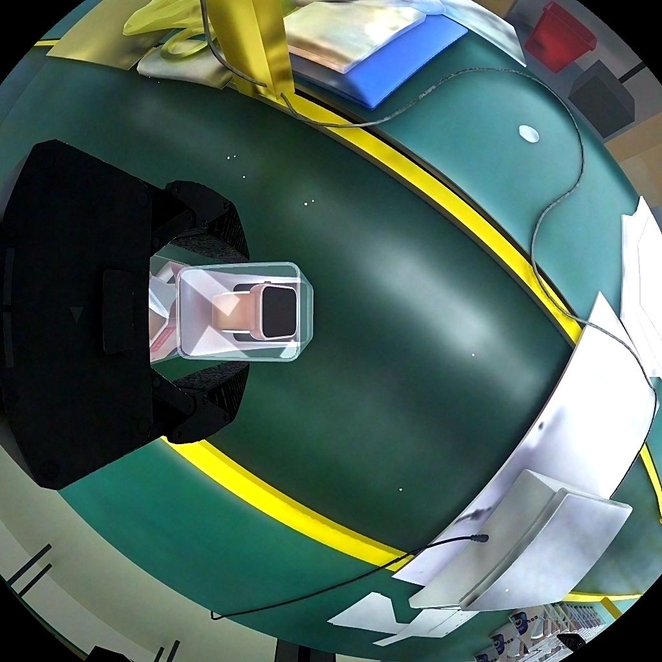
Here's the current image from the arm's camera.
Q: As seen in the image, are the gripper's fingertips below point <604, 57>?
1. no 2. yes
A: 2
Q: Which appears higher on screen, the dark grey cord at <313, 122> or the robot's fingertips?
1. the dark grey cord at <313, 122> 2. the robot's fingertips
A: 1
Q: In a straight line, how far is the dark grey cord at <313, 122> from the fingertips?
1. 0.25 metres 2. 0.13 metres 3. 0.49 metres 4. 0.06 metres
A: 1
